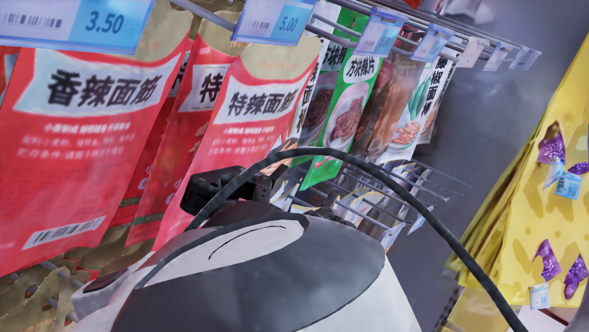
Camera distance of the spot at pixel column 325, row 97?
The depth is 99.7 cm.
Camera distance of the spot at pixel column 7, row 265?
The depth is 52.9 cm.
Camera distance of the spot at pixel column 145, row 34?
The depth is 49.7 cm.
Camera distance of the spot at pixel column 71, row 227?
The depth is 56.5 cm.
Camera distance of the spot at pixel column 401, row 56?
The depth is 107.0 cm.
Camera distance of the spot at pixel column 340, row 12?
The depth is 92.1 cm.
